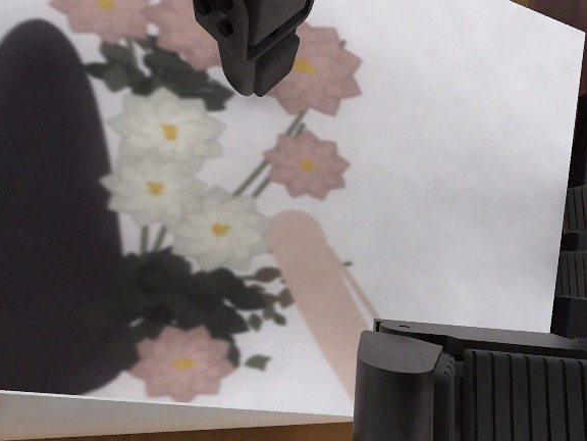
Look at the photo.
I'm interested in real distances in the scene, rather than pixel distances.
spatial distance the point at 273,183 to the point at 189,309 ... 5.7 centimeters
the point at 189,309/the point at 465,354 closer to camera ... the point at 465,354
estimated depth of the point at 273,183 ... 11.2 centimeters
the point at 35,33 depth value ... 10.7 centimeters
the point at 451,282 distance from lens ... 11.8 centimeters
